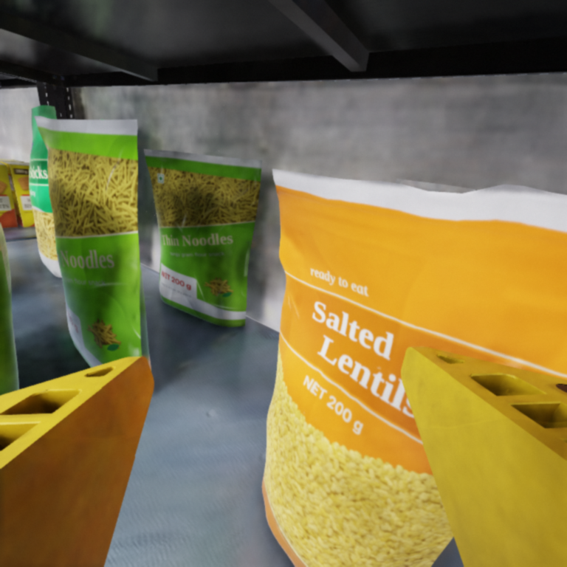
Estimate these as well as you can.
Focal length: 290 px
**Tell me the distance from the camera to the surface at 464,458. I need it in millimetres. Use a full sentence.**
The distance between the lens and the surface at 464,458 is 68 millimetres.

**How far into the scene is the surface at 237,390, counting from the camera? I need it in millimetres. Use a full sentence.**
By my estimate, the surface at 237,390 is 349 millimetres from the camera.

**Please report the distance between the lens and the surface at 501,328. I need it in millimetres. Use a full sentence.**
In this image, the depth of the surface at 501,328 is roughly 110 millimetres.

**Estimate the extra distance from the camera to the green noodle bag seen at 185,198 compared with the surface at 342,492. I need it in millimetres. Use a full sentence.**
Depth-wise, the green noodle bag seen at 185,198 exceeds the surface at 342,492 by 280 millimetres.

